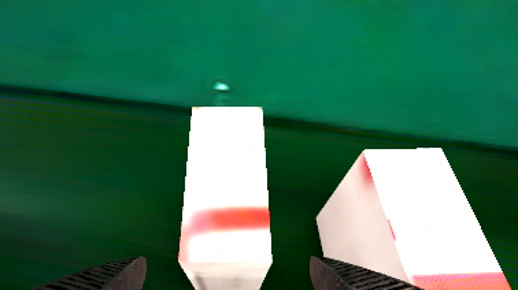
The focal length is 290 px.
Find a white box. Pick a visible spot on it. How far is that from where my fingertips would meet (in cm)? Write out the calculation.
Where the fingertips would meet: pixel (228, 255), depth ≈ 15.3 cm
White box: pixel (217, 238), depth ≈ 19.5 cm
Forward = object depth - fingertip depth = 19.5 - 15.3 = 4.2 cm
Right of the fingertips ≈ -0.7 cm
Down from the fingertips ≈ 0.0 cm
Distance = √(forward² + right² + down²) = √(4.2² + (-0.7)² + 0.0²) = 4.3 cm
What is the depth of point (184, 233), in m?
0.20
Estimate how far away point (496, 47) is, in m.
0.49
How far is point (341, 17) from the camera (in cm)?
53.1
